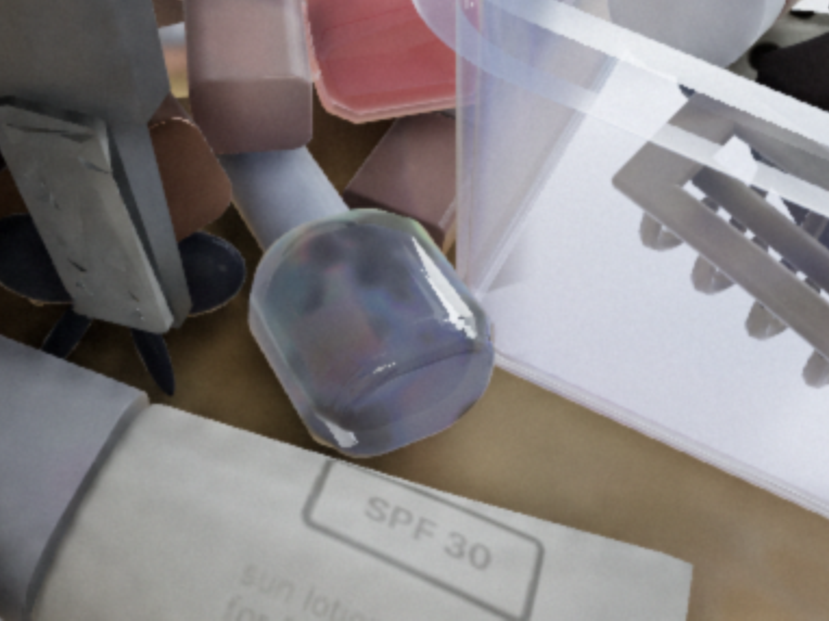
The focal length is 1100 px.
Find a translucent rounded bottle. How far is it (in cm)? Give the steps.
Location: (367, 315)
Edges: (311, 221), (433, 433)
Size in the image = sqrt((433 - 311)**2 + (433 - 221)**2) = 245 px
Real size ~ 3.8 cm
Distance from the camera = focal length * real size / size in the image = 1100 * 3.8 / 245 = 17.1 cm
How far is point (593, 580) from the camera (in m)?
0.159
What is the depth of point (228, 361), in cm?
18.1
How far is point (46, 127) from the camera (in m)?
0.129
